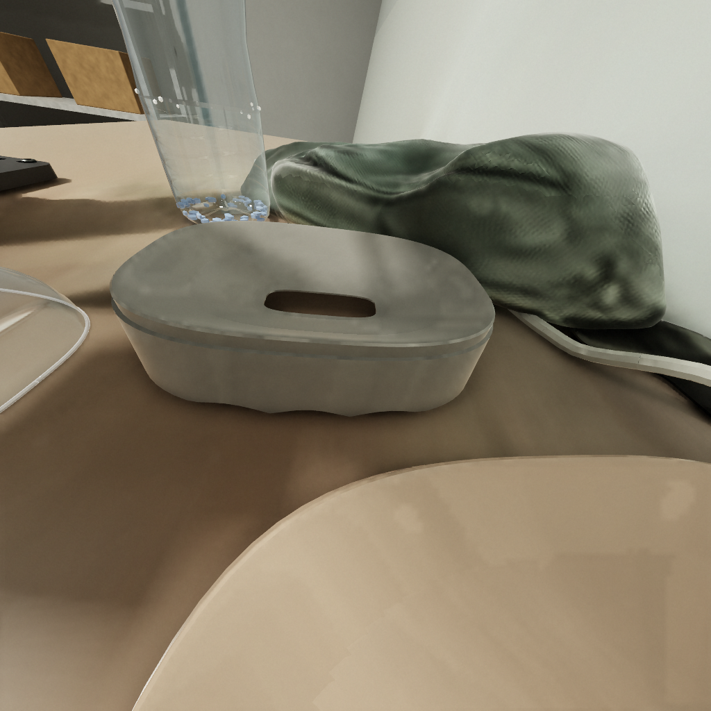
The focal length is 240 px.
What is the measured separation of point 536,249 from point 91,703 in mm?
183

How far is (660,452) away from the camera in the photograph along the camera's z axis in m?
0.093

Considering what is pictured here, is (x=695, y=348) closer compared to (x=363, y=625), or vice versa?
(x=363, y=625)

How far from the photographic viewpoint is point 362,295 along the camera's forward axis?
0.388 ft

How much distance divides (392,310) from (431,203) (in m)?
0.061

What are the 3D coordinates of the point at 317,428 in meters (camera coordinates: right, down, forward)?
(-0.013, 0.025, 0.083)

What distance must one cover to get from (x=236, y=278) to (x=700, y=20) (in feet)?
1.044

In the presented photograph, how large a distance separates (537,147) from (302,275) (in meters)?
0.117

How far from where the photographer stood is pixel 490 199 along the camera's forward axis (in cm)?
10.7

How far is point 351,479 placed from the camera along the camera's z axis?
0.239ft

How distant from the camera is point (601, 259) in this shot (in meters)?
0.110

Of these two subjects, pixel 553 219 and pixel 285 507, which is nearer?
pixel 285 507

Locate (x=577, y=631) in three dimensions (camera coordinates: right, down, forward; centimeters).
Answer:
(3.6, 4.5, 4.0)

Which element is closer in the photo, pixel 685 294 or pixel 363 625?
pixel 363 625

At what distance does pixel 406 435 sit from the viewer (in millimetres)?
85

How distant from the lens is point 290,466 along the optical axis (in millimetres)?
74

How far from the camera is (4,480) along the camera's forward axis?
0.207ft
